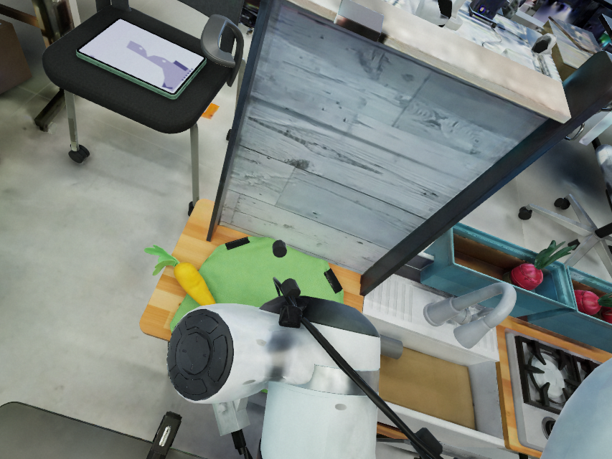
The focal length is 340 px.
distant one of the tablet near (x=161, y=57), the red radish near (x=585, y=305): tablet
the point at (x=382, y=286) distance from viewpoint (millimeters): 761
the point at (x=16, y=75) distance from viewpoint (millimeters): 1330
nearer the camera, the grey faucet near (x=469, y=338) or the point at (x=254, y=47): point at (x=254, y=47)
